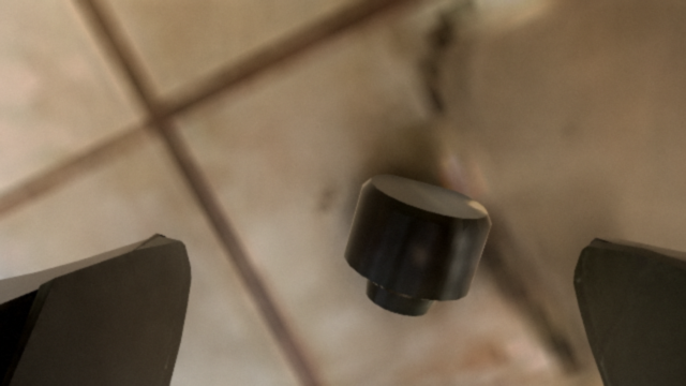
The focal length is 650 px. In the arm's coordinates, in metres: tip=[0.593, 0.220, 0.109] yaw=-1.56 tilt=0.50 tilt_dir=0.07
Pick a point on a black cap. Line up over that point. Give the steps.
Black cap: at (403, 220)
Where the gripper would land: (377, 197)
Error right in the picture ≈ 0.006 m
Error up in the picture ≈ -0.003 m
Picture right, in the arm's axes = (cos(yaw), sin(yaw)) = (cos(-1.56), sin(-1.56)) = (0.011, -1.000)
Picture up, in the arm's axes = (-sin(yaw), cos(yaw)) = (1.000, 0.011)
Move = error right × picture right + error up × picture up = 0.006 × (0.011, -1.000) + (-0.003) × (1.000, 0.011) = (-0.003, -0.006) m
Goal = tip + move = (0.593, 0.220) + (-0.003, -0.006) = (0.590, 0.214) m
Length of the move = √((-0.003)² + (-0.006)²) = 0.007 m
Lined up before the move (within 0.02 m)? 0.007 < 0.02, so yes
